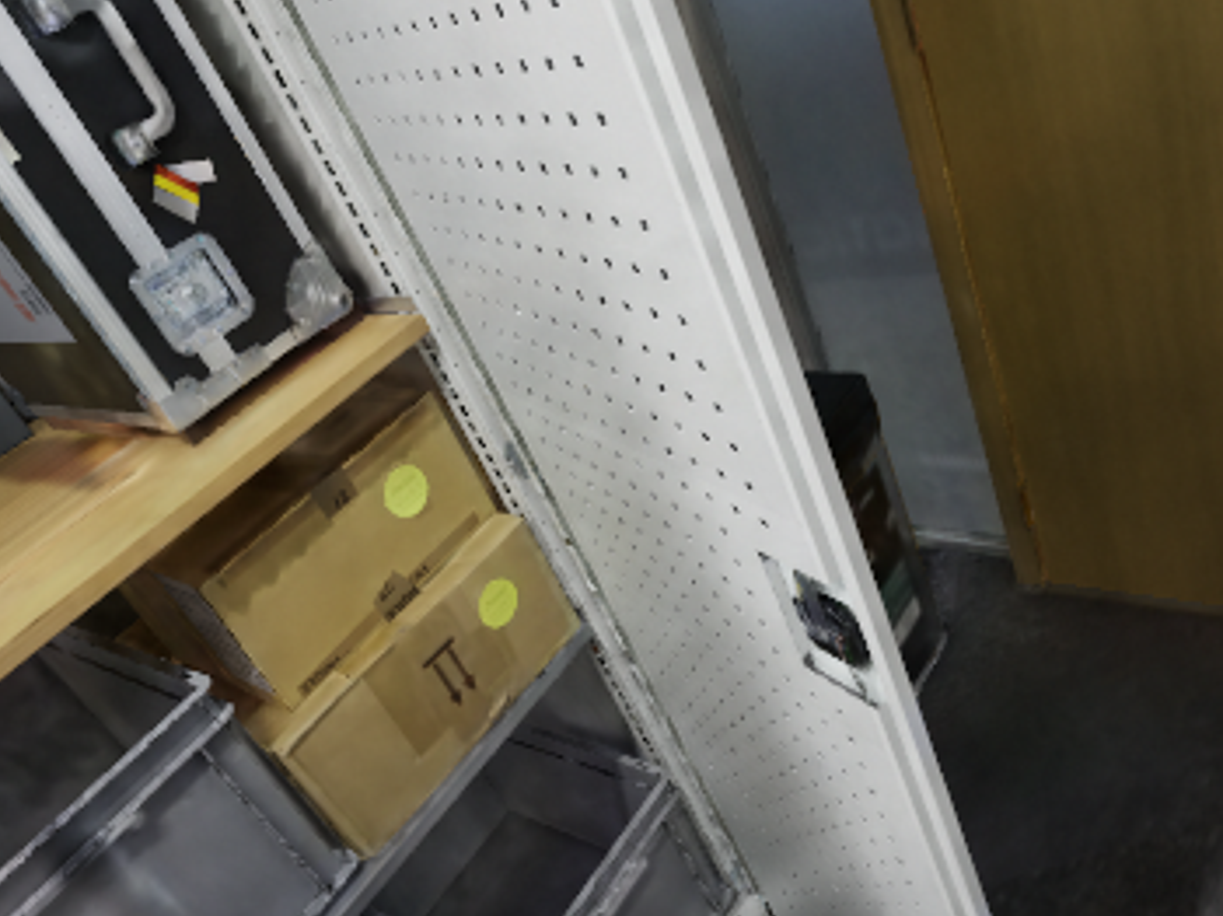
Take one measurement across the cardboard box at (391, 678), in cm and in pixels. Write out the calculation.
True span ≈ 42.1 cm
Endpoints: (283, 774), (541, 547)
Span in the image = sqrt((541 - 283)^2 + (774 - 547)^2) = 344 px
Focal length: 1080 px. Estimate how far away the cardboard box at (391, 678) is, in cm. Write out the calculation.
Distance from the camera = focal length * true span / span in the image = 1080 * 42.1 / 344 = 132.2 cm
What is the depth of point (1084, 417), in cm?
195.6
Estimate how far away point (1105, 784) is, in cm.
184.8
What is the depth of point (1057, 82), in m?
1.603
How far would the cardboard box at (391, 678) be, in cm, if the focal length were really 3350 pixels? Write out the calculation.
Distance from the camera = focal length * true span / span in the image = 3350 * 42.1 / 344 = 410.0 cm
